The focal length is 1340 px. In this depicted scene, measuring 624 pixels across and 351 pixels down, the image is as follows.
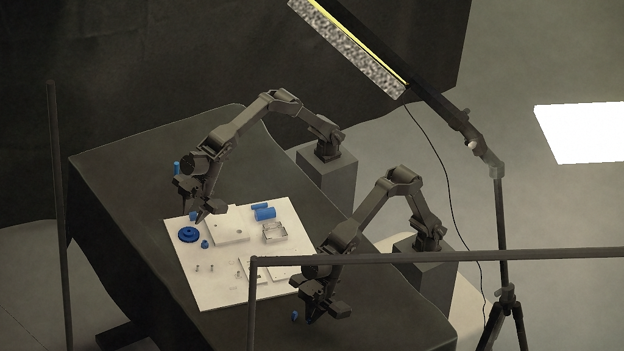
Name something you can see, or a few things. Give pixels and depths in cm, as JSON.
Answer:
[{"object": "light stand", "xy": [405, 73], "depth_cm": 332.0}]

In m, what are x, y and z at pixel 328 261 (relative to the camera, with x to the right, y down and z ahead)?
(0.032, 0.162, 2.543)

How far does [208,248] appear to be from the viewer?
12.598 feet

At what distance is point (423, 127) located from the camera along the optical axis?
18.276 feet

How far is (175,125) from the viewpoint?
427.2cm

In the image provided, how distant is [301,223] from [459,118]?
2.687 ft

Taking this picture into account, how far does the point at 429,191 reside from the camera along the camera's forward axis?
5.26m

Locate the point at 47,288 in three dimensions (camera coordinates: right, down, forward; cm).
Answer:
(-92.9, 39.7, 472.3)

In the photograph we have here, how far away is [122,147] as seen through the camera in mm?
4172

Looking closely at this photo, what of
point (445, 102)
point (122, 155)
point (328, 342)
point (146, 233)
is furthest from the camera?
point (122, 155)

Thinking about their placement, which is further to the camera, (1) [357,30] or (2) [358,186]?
(2) [358,186]

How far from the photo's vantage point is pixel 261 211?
12.889 ft

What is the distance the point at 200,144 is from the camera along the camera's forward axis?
3768mm

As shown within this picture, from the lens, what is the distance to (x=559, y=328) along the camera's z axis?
4.74 meters

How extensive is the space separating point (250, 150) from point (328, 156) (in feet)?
0.81

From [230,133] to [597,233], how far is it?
1.94 metres

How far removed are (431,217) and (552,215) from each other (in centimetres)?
154.6

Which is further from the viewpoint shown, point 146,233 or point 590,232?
point 590,232
